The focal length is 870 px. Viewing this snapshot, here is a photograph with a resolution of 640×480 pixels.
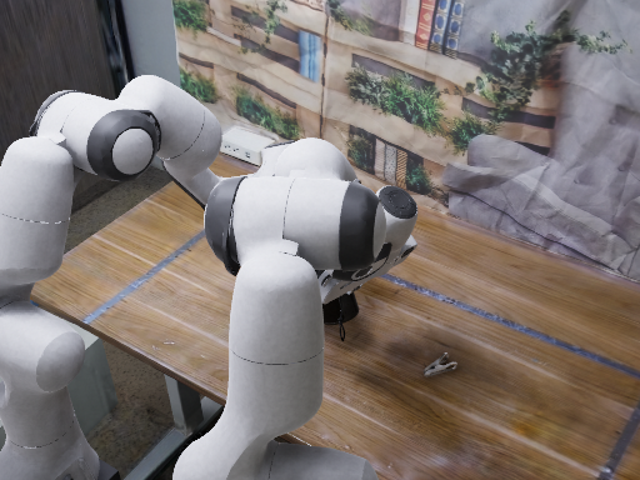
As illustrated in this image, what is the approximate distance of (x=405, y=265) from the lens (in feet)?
6.380

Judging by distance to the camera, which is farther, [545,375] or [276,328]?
[545,375]

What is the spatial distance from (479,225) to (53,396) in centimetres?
110.2

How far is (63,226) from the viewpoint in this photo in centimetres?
125.6

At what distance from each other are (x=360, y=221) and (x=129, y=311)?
3.266ft

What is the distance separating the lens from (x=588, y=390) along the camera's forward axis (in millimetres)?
1634

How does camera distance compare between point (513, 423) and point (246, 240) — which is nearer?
point (246, 240)

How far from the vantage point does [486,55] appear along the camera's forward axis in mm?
1770

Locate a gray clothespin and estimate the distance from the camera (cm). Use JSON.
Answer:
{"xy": [429, 370], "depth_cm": 167.2}

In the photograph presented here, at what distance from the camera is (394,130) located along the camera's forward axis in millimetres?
2019

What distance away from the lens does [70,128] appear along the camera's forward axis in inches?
49.09

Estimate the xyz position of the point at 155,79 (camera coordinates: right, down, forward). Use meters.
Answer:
(-0.250, -0.244, 1.326)

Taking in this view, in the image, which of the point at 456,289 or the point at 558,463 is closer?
the point at 558,463

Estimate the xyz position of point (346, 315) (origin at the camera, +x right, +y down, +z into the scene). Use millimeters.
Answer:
(52, 146, 1691)

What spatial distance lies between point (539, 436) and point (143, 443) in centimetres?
148.8

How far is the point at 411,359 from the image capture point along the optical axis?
5.629ft

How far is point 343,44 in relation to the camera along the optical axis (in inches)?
77.39

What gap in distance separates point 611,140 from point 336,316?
646 mm
